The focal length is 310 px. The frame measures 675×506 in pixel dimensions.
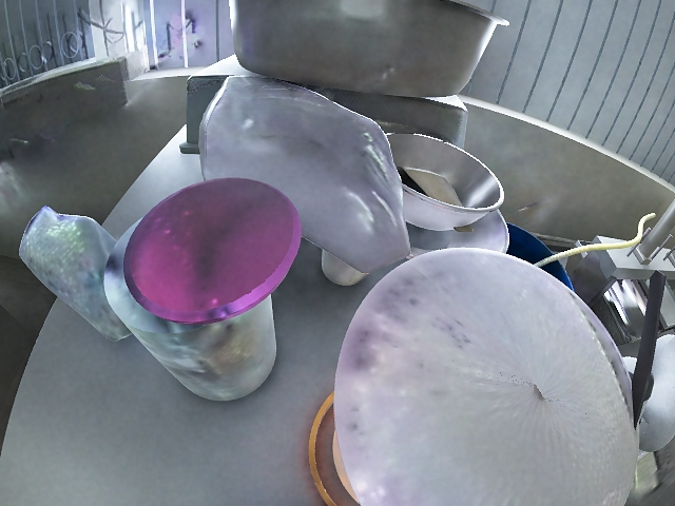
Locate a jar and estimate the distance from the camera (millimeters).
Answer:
(214,237), 152 millimeters

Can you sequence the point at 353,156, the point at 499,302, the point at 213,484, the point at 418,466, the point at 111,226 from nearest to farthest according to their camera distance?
the point at 418,466
the point at 499,302
the point at 213,484
the point at 353,156
the point at 111,226

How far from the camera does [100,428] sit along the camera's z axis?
0.176 metres

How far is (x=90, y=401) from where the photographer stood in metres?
0.189

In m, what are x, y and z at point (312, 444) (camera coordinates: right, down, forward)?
(-0.018, 0.137, 0.191)

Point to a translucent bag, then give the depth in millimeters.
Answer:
[309, 153], 285 millimeters

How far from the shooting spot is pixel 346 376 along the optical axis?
0.305ft

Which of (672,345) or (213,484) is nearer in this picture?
(213,484)

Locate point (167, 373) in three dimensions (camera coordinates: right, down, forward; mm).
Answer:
(-148, 105, 225)

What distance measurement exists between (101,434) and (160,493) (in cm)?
7.3

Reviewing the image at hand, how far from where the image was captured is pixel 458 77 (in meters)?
0.380

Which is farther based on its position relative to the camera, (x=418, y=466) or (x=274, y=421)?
(x=274, y=421)

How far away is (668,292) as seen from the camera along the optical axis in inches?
35.76

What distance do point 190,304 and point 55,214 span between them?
22.2cm

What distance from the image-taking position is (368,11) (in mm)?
270

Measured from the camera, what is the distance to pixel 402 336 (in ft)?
0.335

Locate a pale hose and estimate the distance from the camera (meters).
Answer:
(650, 216), 0.784 meters

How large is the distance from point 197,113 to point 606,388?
0.555 metres

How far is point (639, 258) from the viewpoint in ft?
2.489

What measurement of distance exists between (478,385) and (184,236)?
0.501 ft
